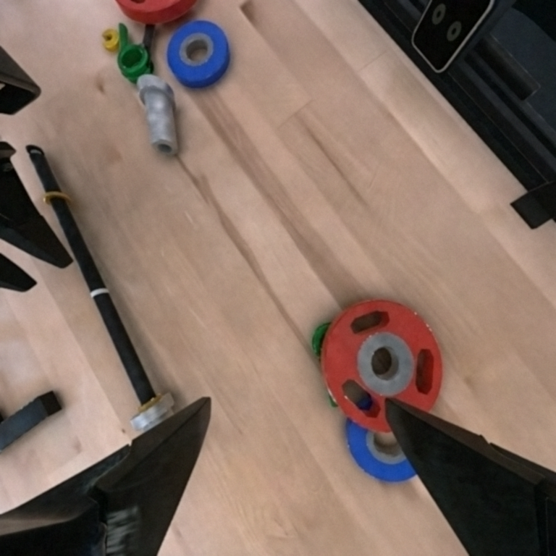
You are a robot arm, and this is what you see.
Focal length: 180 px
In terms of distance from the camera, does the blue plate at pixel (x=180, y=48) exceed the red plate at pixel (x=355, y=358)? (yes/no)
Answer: Yes
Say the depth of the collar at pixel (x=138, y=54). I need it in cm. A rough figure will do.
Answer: 19 cm
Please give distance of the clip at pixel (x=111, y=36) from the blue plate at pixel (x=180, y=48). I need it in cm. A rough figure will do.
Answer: 9 cm
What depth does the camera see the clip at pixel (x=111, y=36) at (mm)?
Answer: 196 mm
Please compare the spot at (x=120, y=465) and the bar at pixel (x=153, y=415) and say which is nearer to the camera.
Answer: The spot at (x=120, y=465)
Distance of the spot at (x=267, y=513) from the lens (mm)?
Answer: 159 mm
